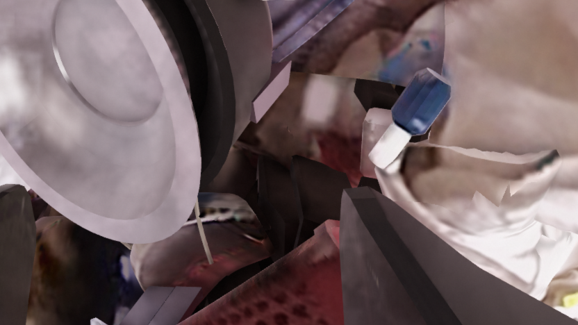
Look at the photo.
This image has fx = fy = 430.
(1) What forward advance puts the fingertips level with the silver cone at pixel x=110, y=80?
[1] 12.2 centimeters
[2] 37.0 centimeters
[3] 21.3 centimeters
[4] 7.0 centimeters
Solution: 1
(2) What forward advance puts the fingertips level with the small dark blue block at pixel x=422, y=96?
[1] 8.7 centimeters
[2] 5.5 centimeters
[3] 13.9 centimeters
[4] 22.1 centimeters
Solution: 1
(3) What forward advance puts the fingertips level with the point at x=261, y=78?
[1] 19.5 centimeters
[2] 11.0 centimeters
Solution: 2
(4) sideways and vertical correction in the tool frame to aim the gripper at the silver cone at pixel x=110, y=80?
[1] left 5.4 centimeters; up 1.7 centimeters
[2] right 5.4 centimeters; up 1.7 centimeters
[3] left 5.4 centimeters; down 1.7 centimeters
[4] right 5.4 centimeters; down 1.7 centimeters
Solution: 1
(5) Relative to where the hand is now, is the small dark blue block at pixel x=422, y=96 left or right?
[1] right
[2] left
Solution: 1
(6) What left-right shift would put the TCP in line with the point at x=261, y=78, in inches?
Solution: right 0.5 inches
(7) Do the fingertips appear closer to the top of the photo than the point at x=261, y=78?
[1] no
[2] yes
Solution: 1
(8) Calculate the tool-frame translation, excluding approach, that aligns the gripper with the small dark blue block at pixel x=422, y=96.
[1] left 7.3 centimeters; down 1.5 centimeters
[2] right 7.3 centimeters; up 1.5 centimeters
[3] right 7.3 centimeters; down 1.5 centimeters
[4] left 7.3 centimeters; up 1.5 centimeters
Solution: 2
